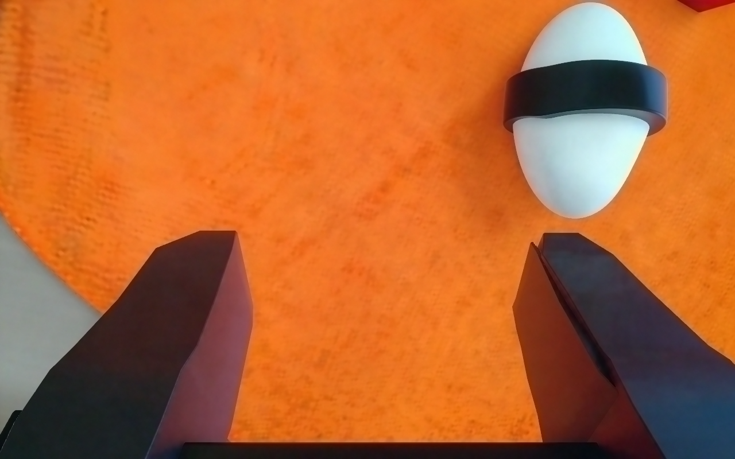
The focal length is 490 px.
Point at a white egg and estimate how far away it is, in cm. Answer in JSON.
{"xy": [583, 145], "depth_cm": 12.0}
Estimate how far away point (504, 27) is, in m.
0.15
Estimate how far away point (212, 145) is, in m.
0.14
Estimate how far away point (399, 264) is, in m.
0.15
